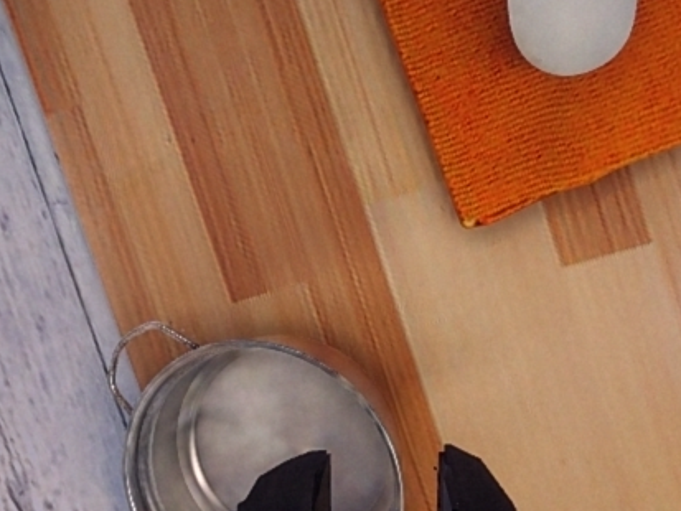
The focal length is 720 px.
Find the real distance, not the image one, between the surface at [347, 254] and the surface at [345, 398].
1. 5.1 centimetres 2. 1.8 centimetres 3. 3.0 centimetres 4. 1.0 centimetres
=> 1
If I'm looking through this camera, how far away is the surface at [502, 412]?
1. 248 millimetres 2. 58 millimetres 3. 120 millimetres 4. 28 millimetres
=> 1
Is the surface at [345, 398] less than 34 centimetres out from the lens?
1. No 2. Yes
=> 2
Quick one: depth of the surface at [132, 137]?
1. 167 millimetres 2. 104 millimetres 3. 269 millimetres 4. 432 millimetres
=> 3
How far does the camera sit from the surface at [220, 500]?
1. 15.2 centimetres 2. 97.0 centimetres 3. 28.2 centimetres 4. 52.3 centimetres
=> 3
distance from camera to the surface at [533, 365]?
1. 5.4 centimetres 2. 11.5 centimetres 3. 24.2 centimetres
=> 3
